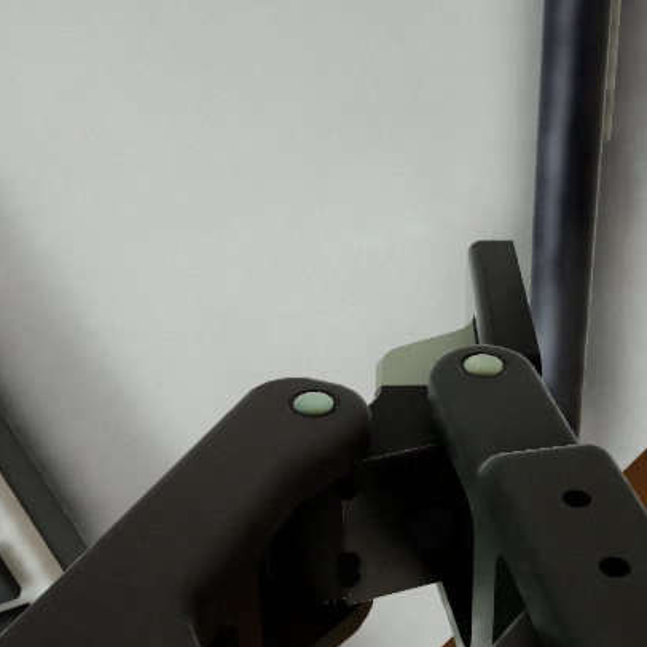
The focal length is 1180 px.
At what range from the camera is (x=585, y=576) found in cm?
9.0

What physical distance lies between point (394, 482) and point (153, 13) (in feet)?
0.285

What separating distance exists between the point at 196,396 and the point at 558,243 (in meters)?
0.068

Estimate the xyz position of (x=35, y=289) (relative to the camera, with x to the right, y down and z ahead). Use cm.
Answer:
(-4.7, -0.6, 19.6)

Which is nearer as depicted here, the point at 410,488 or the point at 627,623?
the point at 627,623

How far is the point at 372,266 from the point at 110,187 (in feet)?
0.142

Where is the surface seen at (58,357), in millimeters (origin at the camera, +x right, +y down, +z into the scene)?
(-44, 6, 202)

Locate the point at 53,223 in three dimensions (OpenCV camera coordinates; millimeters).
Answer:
(-43, -16, 190)

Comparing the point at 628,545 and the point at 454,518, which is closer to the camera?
the point at 628,545

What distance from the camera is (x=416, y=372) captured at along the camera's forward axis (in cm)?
13.8

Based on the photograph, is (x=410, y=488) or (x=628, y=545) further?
(x=410, y=488)

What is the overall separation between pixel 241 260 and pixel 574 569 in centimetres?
11.1

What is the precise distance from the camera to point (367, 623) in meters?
0.228

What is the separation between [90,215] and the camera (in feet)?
0.621

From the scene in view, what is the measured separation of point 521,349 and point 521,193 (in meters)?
0.055

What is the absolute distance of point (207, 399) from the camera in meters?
0.205

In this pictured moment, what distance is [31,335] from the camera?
20.0 cm

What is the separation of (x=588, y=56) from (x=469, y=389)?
0.214ft

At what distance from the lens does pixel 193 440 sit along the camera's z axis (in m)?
0.209

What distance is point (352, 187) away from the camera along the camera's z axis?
0.609 feet

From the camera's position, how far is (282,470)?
11.2cm
